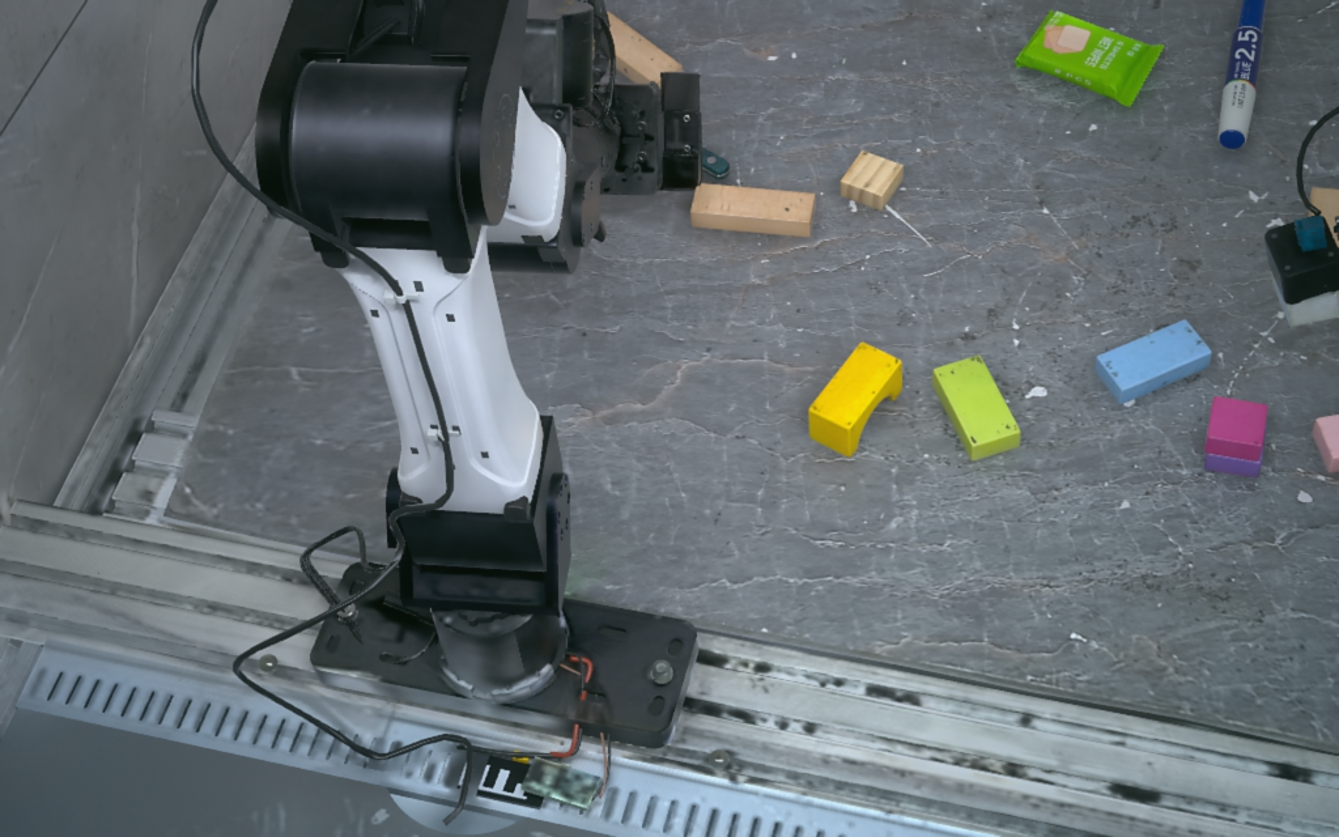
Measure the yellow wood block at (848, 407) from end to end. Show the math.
Physical size ≈ 6.5 cm
Edge pixels: (821, 443), (890, 354)
Apparent size = √((890 − 821)² + (443 − 354)²) = 113 px
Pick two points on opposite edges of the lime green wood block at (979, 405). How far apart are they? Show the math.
Physical size ≈ 3.2 cm
Edge pixels: (950, 420), (1001, 395)
Apparent size = √((1001 − 950)² + (420 − 395)²) = 57 px
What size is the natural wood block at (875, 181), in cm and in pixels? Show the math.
Physical size ≈ 3.3 cm
Edge pixels: (847, 171), (896, 189)
Apparent size = √((896 − 847)² + (189 − 171)²) = 52 px
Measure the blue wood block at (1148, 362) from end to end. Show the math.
Physical size ≈ 6.3 cm
Edge pixels: (1102, 383), (1202, 340)
Apparent size = √((1202 − 1102)² + (383 − 340)²) = 109 px
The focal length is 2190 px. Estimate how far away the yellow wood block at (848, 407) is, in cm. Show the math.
Depth = focal length × physical size ÷ apparent size = 2190 × 6.5 ÷ 113 = 126.0 cm
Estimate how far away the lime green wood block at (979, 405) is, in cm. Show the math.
Depth = focal length × physical size ÷ apparent size = 2190 × 3.2 ÷ 57 = 122.9 cm
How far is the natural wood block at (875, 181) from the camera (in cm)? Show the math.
Depth = focal length × physical size ÷ apparent size = 2190 × 3.3 ÷ 52 = 139.0 cm
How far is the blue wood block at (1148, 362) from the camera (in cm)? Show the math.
Depth = focal length × physical size ÷ apparent size = 2190 × 6.3 ÷ 109 = 126.6 cm
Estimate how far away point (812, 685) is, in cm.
117.1
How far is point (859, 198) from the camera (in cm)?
137.0
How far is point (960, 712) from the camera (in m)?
1.165
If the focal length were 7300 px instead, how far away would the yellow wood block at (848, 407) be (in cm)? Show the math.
Depth = focal length × physical size ÷ apparent size = 7300 × 6.5 ÷ 113 = 419.9 cm
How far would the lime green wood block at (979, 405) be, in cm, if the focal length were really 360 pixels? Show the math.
Depth = focal length × physical size ÷ apparent size = 360 × 3.2 ÷ 57 = 20.2 cm
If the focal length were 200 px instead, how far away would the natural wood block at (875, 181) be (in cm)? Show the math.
Depth = focal length × physical size ÷ apparent size = 200 × 3.3 ÷ 52 = 12.7 cm
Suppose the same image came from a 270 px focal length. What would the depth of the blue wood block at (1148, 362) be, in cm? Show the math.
Depth = focal length × physical size ÷ apparent size = 270 × 6.3 ÷ 109 = 15.6 cm
